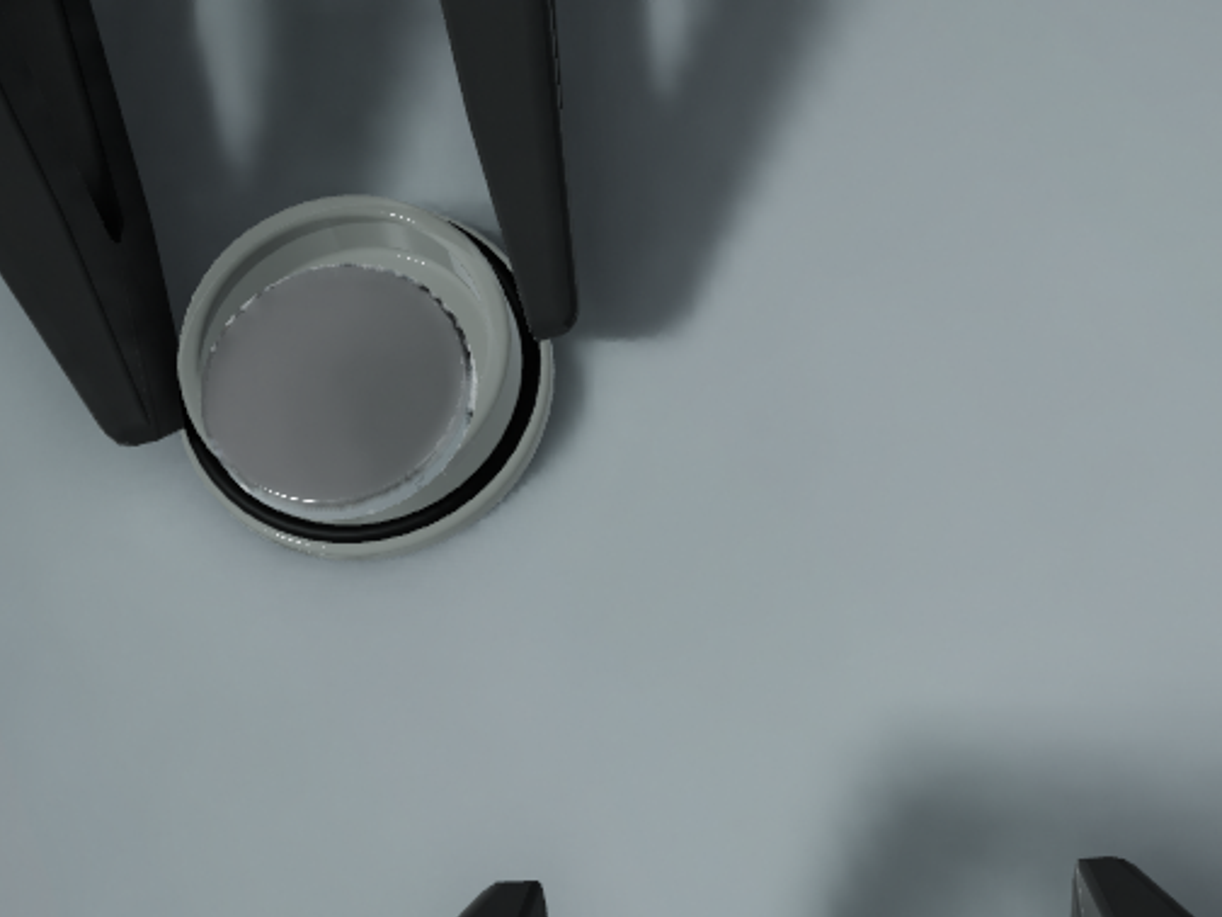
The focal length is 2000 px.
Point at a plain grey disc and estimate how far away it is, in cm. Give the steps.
Pixel: (377, 365)
Edges: (201, 391), (474, 391)
Apparent size = 474 - 201 = 273 px
True size: about 2.0 cm
Depth = focal length * true size / apparent size = 2000 * 2.0 / 273 = 14.7 cm
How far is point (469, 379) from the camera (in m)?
0.15
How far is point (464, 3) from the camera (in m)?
0.13
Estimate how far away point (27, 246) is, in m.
0.14
